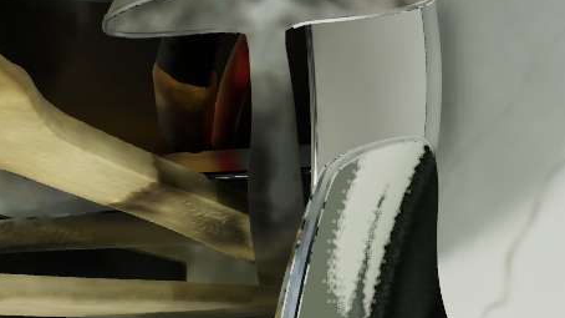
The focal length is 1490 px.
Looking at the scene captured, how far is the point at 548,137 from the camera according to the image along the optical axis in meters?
0.494

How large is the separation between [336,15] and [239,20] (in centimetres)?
2.2

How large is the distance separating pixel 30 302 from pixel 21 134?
0.071m

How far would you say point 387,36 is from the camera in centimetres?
41.3

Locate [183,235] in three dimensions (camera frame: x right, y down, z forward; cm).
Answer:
(-2.9, 2.2, 44.3)

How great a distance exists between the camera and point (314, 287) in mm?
137

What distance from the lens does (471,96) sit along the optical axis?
1.645ft

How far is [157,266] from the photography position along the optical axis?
19.61 inches

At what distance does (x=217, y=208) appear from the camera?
41.3 centimetres

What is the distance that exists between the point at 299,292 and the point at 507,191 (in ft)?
1.326

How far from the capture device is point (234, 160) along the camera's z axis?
1.501ft

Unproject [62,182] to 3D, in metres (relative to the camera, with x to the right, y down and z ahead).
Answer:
(-0.054, 0.006, 0.371)

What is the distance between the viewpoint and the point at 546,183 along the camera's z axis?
1.624ft
